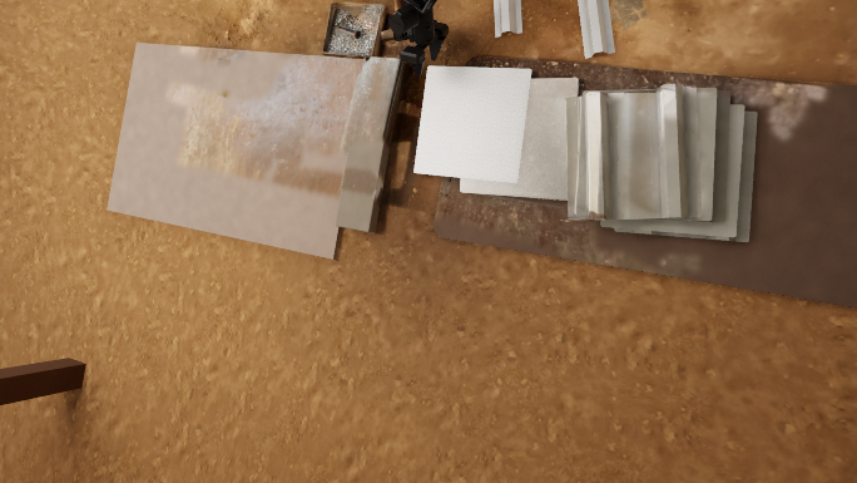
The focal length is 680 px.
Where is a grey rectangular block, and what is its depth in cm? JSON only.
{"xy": [360, 202], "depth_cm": 202.5}
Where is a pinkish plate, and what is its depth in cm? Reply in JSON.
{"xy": [270, 168], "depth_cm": 220.7}
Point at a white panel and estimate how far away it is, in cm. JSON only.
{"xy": [484, 108], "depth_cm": 191.4}
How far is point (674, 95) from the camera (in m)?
1.616
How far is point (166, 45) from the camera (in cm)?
243.4
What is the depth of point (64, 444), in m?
2.499
